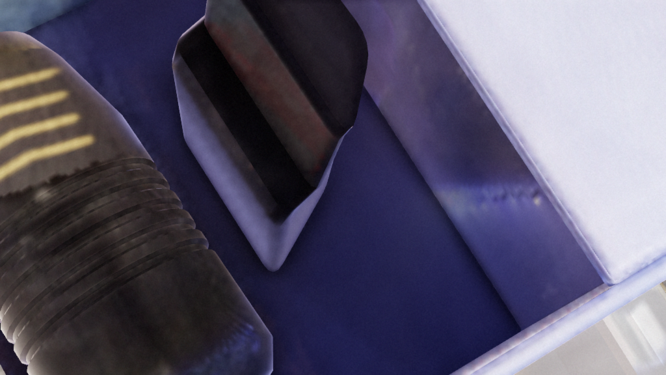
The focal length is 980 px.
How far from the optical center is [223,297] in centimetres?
20.6

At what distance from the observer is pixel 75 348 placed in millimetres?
195

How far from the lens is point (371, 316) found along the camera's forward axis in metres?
0.25

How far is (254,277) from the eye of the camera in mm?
247

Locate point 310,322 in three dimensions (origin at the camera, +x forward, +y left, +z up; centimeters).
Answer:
(24.5, 0.6, -3.4)

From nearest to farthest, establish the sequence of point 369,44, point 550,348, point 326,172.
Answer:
point 550,348 → point 326,172 → point 369,44

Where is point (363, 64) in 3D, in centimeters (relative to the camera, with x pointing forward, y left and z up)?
(17.7, -0.5, 2.2)

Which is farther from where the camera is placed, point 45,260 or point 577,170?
point 45,260

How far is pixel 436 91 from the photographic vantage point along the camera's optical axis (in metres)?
0.22

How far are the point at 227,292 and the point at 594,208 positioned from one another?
10.9 cm

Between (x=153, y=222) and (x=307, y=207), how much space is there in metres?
0.04

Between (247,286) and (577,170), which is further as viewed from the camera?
(247,286)

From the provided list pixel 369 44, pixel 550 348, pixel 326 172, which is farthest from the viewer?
pixel 369 44

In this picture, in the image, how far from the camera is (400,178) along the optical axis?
258 millimetres

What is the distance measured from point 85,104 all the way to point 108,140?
10 millimetres

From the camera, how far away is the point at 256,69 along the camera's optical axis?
190 mm

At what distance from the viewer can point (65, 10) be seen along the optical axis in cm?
26.2

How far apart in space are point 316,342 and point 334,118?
87mm

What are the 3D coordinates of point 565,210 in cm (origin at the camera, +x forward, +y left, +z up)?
(11.5, -2.7, -0.3)

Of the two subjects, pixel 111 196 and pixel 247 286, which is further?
pixel 247 286

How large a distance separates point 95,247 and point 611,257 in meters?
0.12

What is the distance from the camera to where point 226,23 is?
7.58 inches

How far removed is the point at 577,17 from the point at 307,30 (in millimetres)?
65
